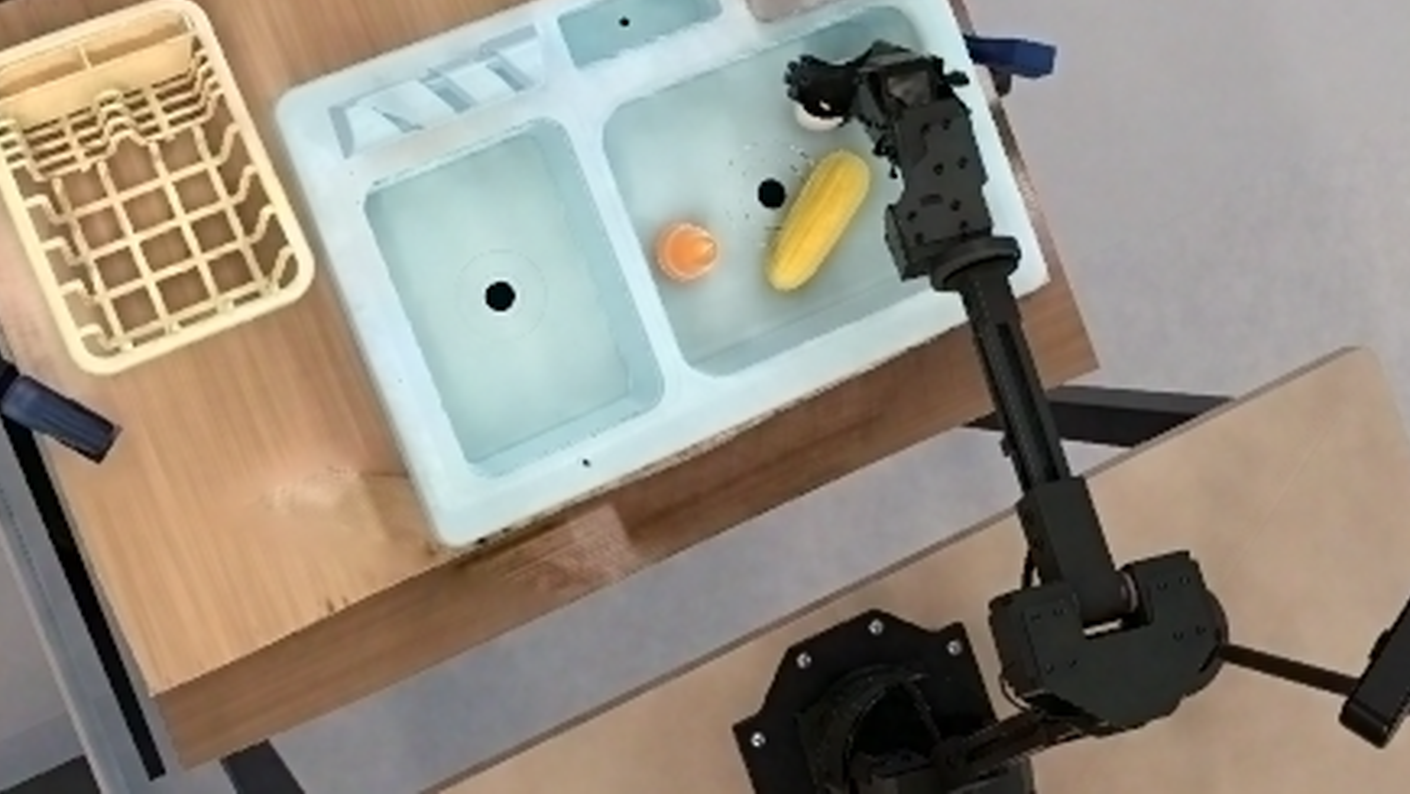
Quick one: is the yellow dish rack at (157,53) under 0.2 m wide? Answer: Yep.
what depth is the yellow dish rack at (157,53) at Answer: Depth: 1.34 m.
